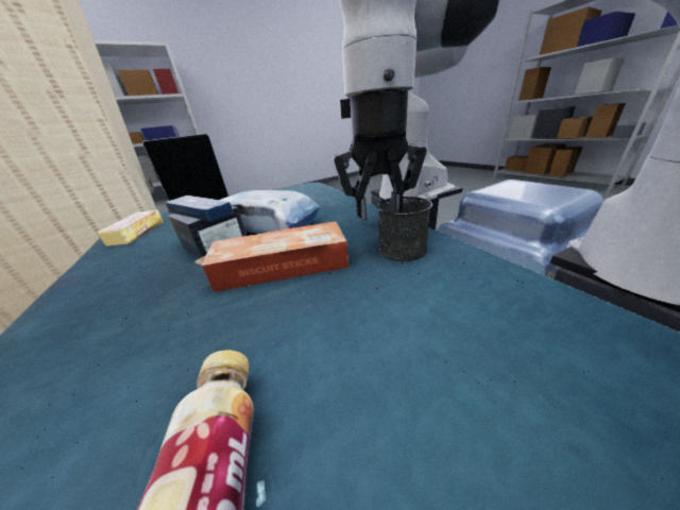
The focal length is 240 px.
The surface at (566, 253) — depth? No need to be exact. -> ~0.35 meters.
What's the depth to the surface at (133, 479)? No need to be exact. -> ~0.18 meters.
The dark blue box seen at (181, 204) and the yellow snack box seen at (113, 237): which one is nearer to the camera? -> The dark blue box.
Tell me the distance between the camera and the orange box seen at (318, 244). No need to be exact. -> ~0.37 meters.
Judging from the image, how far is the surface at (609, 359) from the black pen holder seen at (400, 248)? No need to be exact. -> ~0.25 meters.
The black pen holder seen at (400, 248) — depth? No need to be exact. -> ~0.39 meters.
